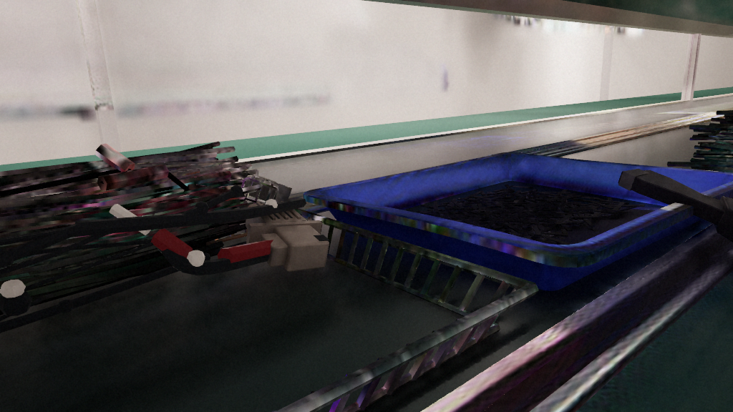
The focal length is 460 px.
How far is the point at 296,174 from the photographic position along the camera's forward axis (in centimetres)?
78.8

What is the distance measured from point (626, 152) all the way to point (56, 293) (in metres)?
0.899

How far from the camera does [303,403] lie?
16.5cm

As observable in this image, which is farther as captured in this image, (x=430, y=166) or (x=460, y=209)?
(x=430, y=166)

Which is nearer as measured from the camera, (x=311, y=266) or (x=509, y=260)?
(x=509, y=260)

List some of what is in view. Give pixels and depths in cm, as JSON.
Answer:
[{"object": "wire harness", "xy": [301, 244], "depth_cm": 33.2}, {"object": "tie offcuts", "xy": [593, 208], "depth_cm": 45.6}]

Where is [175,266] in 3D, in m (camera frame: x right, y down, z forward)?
(-0.105, 0.033, 0.255)

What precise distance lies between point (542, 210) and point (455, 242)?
159 millimetres

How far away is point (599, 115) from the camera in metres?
1.739

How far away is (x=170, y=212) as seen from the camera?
37.3 cm

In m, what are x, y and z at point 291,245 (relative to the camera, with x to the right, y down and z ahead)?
(-0.053, 0.028, 0.329)

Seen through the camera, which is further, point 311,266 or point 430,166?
point 430,166

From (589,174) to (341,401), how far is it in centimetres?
50.2

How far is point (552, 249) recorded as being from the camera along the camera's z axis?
25.8 cm

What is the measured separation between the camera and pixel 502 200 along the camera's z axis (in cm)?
50.4

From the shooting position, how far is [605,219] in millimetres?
446

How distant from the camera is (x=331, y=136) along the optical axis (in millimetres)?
1378
